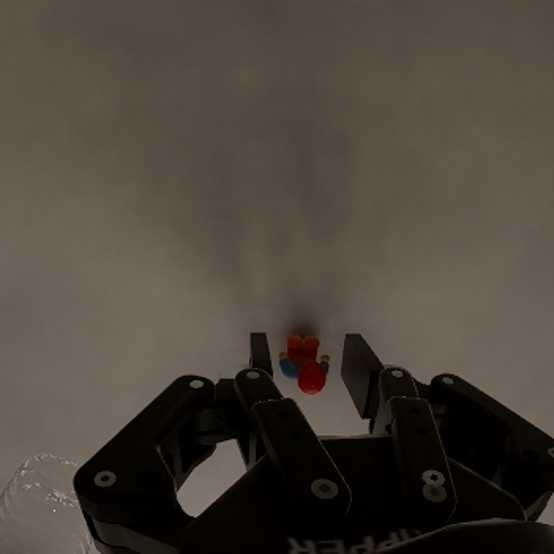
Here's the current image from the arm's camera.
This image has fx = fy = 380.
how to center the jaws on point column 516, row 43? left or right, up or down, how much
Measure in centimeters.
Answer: 12.1cm to the right; 17.1cm up
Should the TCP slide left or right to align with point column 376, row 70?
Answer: right
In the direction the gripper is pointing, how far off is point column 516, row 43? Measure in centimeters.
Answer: 2.0cm
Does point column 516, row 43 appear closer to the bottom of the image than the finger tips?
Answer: no
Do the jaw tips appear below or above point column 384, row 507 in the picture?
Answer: above
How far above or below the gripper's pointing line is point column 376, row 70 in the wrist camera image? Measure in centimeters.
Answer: 13.1cm up
